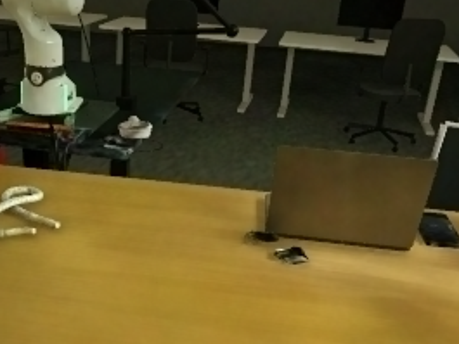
(1) What's the span of the open laptop at (x=385, y=189) along its longest direction?
Solution: Estimated 0.31 metres.
(2) Distance, the white rope at (x=12, y=203) to the open laptop at (x=385, y=189)?
Solution: 0.80 metres or so.
